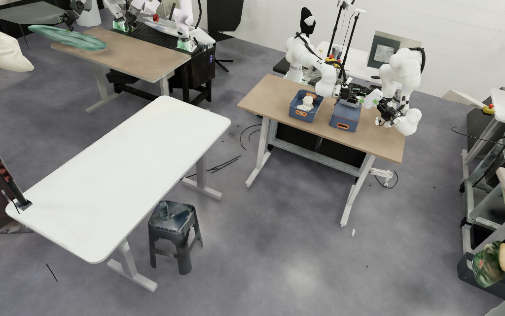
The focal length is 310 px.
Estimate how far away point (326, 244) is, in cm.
254.6
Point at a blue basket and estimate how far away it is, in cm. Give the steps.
Position in the image: (349, 114)
Edges: (331, 111), (359, 118)
Span in the image = sqrt((359 - 331)**2 + (118 - 111)**2) = 29 px
Real span ~ 19.7 cm
Depth = focal length * real span / span in the image = 310 * 19.7 / 29 = 210.6 cm
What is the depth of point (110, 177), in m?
1.703
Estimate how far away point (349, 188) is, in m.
3.031
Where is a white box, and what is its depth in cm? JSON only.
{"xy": [366, 103], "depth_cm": 207.8}
